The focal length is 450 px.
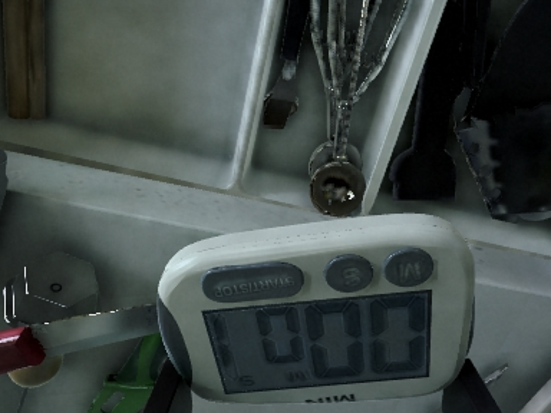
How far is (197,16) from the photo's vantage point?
1.041ft

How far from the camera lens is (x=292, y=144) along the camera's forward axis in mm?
358

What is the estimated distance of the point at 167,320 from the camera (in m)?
0.127

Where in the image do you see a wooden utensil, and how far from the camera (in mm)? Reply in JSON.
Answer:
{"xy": [12, 45], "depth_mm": 316}

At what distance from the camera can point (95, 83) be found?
1.121 ft

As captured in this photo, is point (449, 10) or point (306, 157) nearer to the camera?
point (449, 10)

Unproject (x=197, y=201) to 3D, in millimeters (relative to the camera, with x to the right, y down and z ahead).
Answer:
(-41, -3, 238)

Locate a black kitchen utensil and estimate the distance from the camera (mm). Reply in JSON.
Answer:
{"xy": [284, 106], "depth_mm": 337}

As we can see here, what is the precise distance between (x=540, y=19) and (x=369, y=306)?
0.823 ft

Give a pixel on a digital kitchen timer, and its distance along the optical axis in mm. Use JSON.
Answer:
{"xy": [350, 336], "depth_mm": 127}

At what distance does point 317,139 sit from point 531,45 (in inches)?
6.22

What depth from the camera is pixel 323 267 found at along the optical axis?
0.116 m

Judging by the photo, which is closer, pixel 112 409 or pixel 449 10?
pixel 112 409

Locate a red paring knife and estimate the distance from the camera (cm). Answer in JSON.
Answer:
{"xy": [65, 339], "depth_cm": 15.0}

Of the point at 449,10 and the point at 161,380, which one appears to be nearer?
the point at 161,380

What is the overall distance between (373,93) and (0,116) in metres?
0.274

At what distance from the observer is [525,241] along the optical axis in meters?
0.356

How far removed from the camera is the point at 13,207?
0.214 metres

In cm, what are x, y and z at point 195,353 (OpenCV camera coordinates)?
(-2.3, 4.3, 13.3)

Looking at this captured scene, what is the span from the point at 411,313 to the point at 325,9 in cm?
25.2

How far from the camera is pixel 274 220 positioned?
9.36 inches
